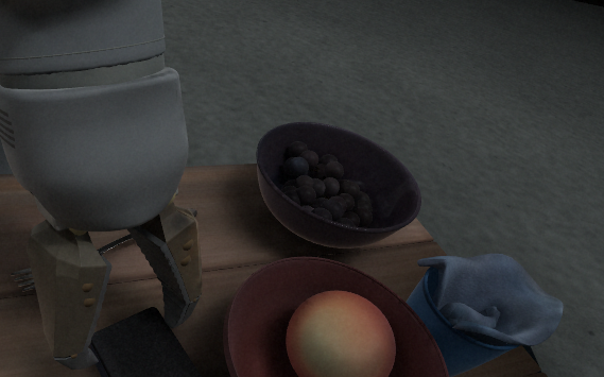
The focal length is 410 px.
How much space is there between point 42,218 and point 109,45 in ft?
0.824

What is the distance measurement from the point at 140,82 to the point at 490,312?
292 millimetres

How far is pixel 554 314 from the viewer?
31.9cm

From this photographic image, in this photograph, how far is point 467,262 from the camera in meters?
0.343

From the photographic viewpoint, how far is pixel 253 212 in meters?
0.431

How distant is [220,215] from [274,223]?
0.057m

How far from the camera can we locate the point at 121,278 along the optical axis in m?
0.313

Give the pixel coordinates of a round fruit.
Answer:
[361,345]

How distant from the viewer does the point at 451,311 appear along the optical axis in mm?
300

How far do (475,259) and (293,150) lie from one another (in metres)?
0.200

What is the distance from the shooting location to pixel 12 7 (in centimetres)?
13.4

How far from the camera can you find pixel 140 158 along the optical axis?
0.563 feet

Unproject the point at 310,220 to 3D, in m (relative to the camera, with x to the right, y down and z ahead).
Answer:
(-0.002, 0.030, 0.361)

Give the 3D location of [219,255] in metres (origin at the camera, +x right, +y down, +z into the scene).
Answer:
(-0.084, 0.065, 0.371)

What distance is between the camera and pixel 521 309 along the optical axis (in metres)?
0.325
